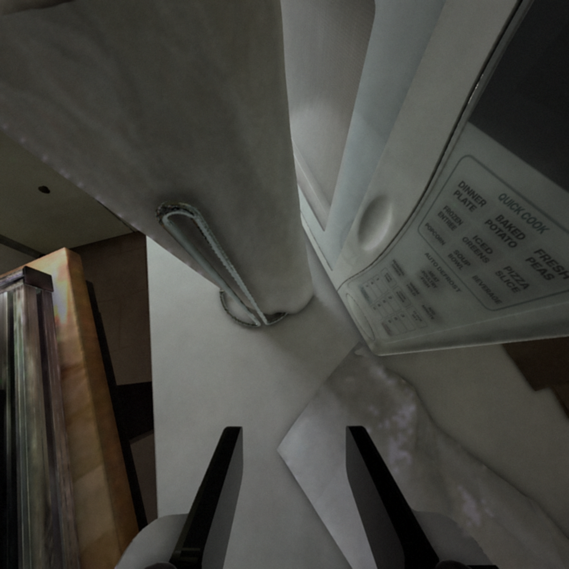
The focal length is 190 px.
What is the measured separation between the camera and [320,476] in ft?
0.650

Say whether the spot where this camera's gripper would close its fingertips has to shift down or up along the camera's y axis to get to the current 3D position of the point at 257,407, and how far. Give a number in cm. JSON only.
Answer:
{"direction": "down", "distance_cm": 9.5}

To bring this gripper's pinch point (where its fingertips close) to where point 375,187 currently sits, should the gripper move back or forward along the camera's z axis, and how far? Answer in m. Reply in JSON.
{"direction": "forward", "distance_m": 0.058}

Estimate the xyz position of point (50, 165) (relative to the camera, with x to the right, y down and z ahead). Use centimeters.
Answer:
(-7.8, -4.0, 6.3)

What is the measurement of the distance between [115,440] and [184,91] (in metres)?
0.387

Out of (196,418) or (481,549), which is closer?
(481,549)

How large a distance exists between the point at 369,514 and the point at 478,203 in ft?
0.406

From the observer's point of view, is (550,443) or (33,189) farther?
(33,189)

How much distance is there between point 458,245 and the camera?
98 mm

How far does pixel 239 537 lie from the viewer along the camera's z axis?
20.0 centimetres

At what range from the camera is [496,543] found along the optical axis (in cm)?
15.8

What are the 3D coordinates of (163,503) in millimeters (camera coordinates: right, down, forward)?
(-137, 247, 213)

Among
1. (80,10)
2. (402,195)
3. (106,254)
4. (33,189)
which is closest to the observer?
(80,10)

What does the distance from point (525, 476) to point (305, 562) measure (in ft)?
0.851

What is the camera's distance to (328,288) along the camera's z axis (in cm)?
30.9

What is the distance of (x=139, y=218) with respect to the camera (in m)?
0.081

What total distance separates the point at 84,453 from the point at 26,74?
0.369m

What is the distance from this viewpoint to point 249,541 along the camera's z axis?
7.83 inches

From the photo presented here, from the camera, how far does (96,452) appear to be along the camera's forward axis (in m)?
0.232

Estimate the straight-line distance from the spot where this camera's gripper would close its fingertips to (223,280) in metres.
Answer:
0.096

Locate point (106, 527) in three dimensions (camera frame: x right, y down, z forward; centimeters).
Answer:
(-19.4, 26.4, 20.5)

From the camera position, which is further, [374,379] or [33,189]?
[33,189]

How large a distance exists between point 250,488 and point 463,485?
0.220 m

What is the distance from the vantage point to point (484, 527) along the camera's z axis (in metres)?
0.165

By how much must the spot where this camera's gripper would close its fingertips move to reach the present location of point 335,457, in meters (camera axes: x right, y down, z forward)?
(0.052, 0.123, 0.127)

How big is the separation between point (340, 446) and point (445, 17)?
12.38 inches

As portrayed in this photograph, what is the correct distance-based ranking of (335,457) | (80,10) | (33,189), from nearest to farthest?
(80,10) → (335,457) → (33,189)
